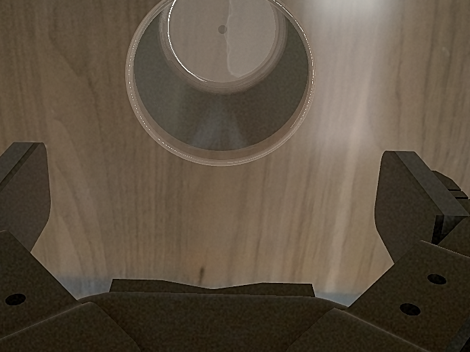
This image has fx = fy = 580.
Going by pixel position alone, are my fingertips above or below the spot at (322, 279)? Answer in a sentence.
In the image, the fingertips are above the spot at (322, 279).
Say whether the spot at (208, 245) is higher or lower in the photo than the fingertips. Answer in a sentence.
In the photo, the spot at (208, 245) appears lower than the fingertips.
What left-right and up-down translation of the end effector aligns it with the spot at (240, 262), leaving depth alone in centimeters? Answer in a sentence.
The offset is 1.6 cm to the right and 13.6 cm down.
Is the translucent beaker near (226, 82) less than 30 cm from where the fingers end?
Yes
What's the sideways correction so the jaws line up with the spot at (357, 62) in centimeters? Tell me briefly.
Looks like 7.7 cm to the right.
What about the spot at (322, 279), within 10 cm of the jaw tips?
No
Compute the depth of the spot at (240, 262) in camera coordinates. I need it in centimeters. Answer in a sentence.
It's roughly 36.0 cm from the lens.
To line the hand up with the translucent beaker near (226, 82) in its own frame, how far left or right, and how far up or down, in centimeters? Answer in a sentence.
To center the translucent beaker near (226, 82) on the tool axis, the gripper moves 0.6 cm to the right and 1.9 cm down.
